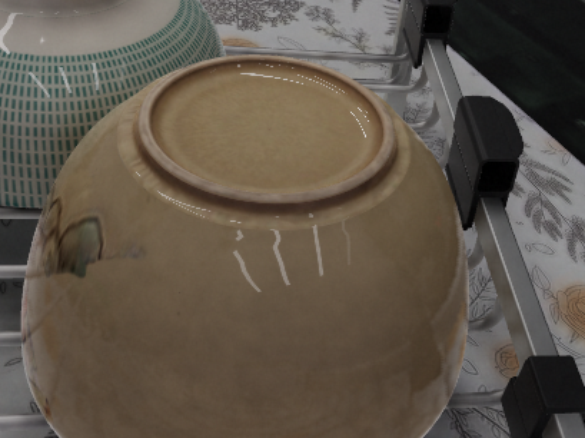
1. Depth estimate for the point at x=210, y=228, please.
0.154 m
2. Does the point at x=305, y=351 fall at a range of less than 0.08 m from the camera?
no
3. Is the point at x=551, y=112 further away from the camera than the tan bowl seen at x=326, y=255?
yes
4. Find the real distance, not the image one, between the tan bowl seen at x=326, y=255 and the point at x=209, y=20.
0.139 m
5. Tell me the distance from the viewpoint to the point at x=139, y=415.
0.164 m
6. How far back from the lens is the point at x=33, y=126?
0.225 m
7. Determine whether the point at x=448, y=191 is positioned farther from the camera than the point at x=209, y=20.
no
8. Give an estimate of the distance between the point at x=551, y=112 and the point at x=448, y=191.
0.223 m
